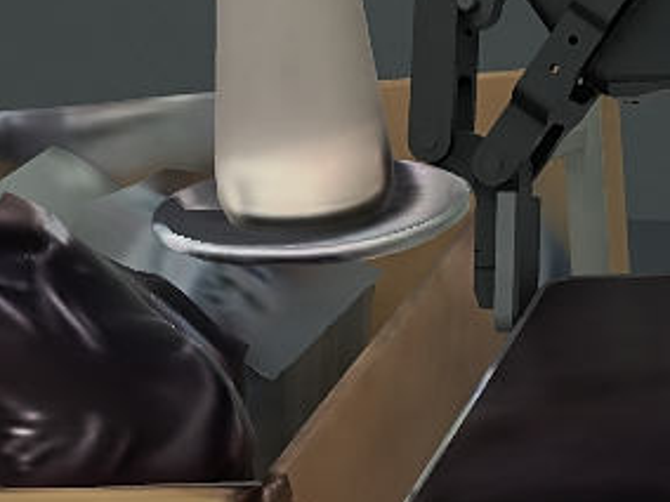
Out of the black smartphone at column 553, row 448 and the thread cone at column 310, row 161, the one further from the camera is the thread cone.
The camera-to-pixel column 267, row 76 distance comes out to 1142 mm.
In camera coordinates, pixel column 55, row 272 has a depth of 1209 mm.
